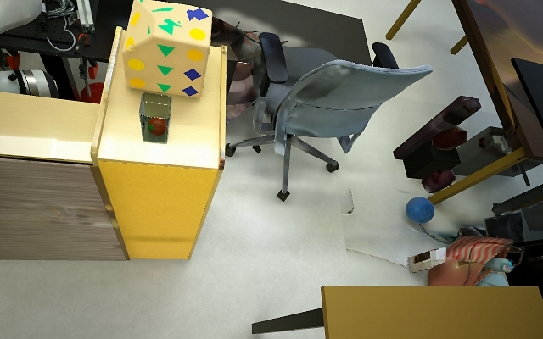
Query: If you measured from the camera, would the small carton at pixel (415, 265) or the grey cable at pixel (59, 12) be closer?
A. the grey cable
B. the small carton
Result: A
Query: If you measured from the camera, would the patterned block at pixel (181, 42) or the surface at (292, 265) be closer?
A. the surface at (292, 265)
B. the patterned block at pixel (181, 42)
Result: B
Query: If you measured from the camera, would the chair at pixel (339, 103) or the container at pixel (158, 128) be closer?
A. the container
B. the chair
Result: A
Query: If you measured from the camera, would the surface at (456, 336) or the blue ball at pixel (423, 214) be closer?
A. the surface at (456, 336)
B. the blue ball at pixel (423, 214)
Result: A
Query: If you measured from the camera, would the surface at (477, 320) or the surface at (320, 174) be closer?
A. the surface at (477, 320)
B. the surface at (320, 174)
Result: A
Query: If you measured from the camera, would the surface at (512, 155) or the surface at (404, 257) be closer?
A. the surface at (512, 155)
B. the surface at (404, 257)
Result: A
